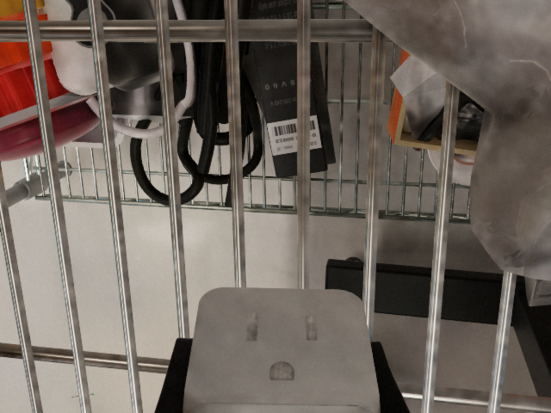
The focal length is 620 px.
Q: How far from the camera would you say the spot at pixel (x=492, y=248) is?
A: Approx. 13.4 cm.
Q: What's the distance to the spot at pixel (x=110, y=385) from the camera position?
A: Approx. 110.7 cm.
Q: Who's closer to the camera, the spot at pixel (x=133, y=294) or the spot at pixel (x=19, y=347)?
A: The spot at pixel (x=19, y=347).
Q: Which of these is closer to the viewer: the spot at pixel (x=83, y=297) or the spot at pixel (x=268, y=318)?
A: The spot at pixel (x=268, y=318).
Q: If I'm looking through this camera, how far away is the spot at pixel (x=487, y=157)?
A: Approx. 13.1 cm.
